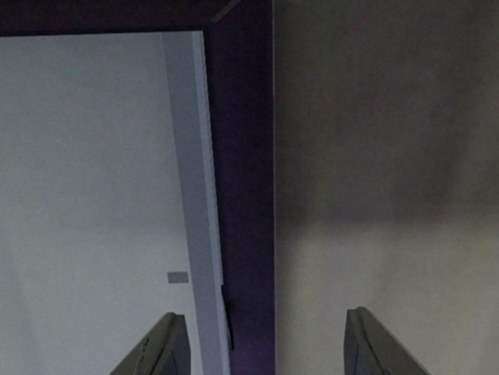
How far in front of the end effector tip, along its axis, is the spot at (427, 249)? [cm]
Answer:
3.3 cm
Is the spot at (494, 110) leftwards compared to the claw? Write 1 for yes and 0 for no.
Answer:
0
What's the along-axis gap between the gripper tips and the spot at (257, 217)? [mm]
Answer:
8 mm
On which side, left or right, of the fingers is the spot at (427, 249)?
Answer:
right
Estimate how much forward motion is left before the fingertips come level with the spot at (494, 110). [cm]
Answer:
3.3 cm
